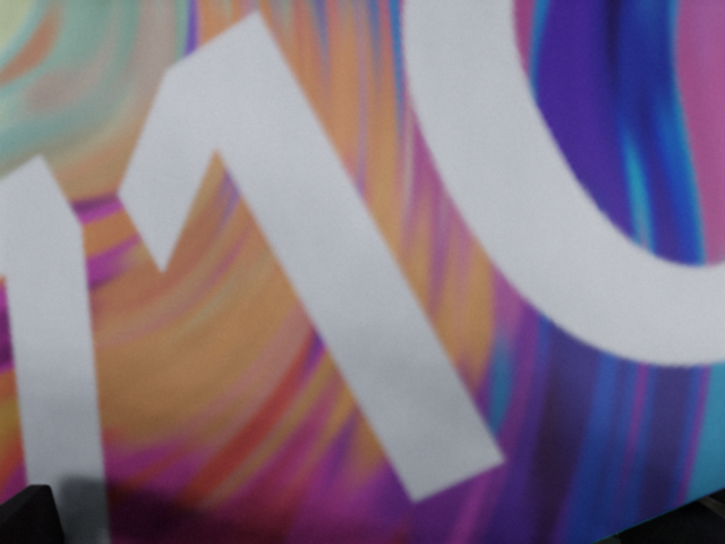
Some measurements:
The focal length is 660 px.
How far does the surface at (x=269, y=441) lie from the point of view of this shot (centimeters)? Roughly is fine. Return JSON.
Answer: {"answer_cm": 10}
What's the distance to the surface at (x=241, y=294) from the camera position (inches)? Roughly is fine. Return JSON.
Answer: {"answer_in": 4}
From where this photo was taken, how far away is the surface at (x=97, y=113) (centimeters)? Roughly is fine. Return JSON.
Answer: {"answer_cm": 10}
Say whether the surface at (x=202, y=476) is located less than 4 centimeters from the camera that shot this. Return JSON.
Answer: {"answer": false}
